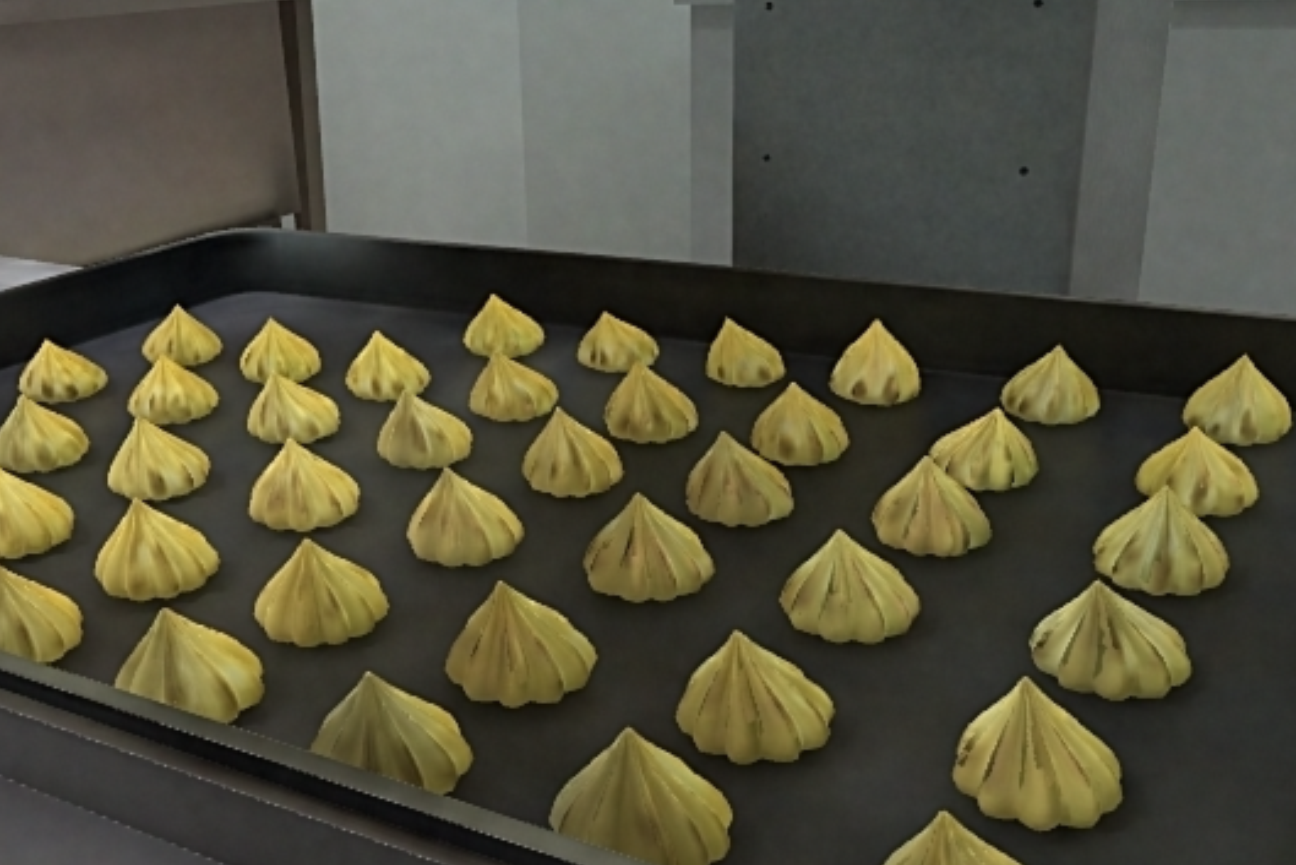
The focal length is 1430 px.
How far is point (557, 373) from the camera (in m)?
0.589
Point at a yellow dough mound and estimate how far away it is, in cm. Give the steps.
Pixel: (123, 569)
Edges: (110, 537), (194, 587)
Size in the image = √((194 − 110)² + (587 − 537)²) = 98 px
Actual size ≈ 2.8 cm
Distance = focal length × actual size / size in the image = 1430 × 2.8 / 98 = 40.9 cm
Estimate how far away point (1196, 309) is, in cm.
52.3
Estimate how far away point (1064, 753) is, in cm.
28.1
